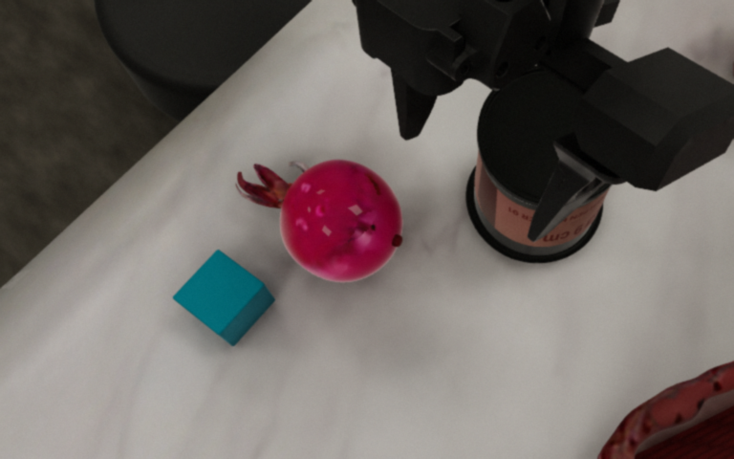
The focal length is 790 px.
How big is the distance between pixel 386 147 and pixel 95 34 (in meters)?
1.12

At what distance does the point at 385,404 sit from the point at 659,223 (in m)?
0.22

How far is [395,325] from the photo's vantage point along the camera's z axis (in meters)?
0.52

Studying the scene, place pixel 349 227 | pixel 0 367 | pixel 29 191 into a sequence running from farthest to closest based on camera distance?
pixel 29 191
pixel 0 367
pixel 349 227

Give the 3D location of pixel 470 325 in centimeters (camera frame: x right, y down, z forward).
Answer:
(6.7, 6.2, 51.4)

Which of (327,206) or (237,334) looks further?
(237,334)

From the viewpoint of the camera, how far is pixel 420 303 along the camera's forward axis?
52.2 cm

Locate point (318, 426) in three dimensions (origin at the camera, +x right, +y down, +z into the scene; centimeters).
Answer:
(-3.1, 12.5, 50.1)

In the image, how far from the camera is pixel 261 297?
505 mm

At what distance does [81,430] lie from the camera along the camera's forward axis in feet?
1.69

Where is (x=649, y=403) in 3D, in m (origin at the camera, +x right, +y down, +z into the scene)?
(0.113, 0.069, 0.315)

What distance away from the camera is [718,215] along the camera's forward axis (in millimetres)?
524

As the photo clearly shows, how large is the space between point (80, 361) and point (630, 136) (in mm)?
399

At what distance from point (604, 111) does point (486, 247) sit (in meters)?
0.25

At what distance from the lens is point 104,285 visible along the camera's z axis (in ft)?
1.80

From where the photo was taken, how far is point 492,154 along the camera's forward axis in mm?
446

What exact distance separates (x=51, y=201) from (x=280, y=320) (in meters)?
1.00

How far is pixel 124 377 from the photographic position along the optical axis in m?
0.52

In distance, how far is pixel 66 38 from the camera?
1502 mm

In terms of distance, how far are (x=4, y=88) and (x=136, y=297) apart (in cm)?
111.3

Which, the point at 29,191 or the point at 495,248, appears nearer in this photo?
the point at 495,248

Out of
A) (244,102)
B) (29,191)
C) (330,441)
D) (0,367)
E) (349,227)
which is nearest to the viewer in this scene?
(349,227)

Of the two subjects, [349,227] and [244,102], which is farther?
[244,102]
